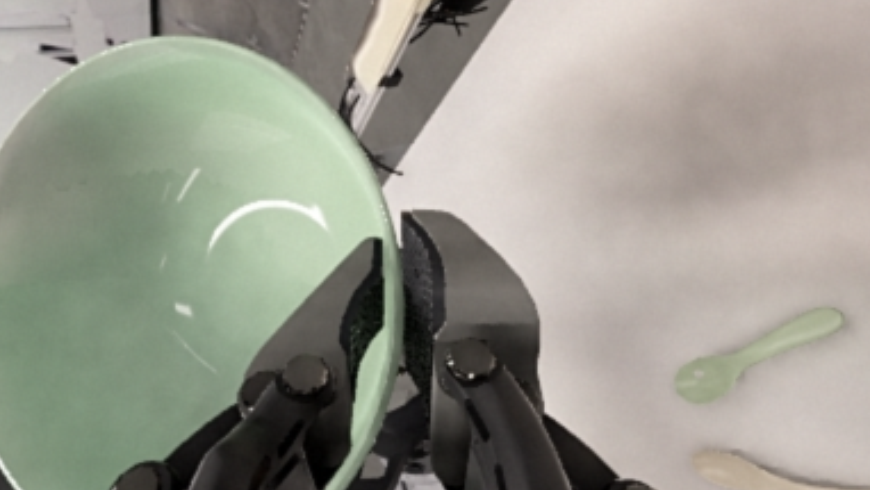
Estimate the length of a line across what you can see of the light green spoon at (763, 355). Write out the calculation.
Real span ≈ 15.7 cm
Opposite edges: (676, 392), (844, 321)
Span in the image = √((844 − 676)² + (392 − 321)²) = 182 px
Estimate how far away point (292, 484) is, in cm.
7.6
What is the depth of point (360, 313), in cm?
10.6
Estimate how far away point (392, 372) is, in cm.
11.1
